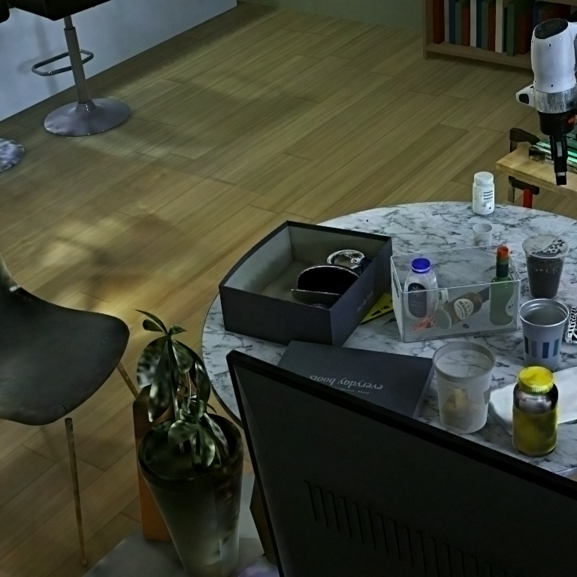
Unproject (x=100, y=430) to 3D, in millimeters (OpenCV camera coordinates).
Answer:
(-563, 426, 3339)

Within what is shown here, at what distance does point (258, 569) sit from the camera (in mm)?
1948

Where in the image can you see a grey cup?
(550, 324)

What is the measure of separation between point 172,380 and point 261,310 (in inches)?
19.67

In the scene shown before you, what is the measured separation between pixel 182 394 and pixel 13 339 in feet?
3.530

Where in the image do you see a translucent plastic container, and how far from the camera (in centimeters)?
[469,383], 202.2 centimeters

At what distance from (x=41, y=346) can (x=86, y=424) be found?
517 millimetres

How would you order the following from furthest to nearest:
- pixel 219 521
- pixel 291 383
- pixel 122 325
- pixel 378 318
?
pixel 122 325 > pixel 378 318 > pixel 219 521 > pixel 291 383

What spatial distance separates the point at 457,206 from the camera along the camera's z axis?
2826 millimetres

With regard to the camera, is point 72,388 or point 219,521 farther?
point 72,388

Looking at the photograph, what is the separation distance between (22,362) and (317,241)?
0.858m

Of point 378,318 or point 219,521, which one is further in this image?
point 378,318

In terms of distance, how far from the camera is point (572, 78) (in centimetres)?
230.5

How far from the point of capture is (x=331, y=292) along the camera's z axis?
2.513 m

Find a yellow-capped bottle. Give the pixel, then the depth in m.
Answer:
(540, 417), 1.967 m

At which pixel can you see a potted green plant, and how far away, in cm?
(200, 470), 191.4 cm

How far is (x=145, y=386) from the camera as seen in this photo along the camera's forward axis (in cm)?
206.3

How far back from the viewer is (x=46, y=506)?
308.6cm

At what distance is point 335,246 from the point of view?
257.9 cm

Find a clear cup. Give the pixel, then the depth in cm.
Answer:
(548,276), 239.1 cm

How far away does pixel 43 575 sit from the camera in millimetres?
2873

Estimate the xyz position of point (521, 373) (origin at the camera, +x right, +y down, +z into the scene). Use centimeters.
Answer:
(41.3, 15.1, 197.7)
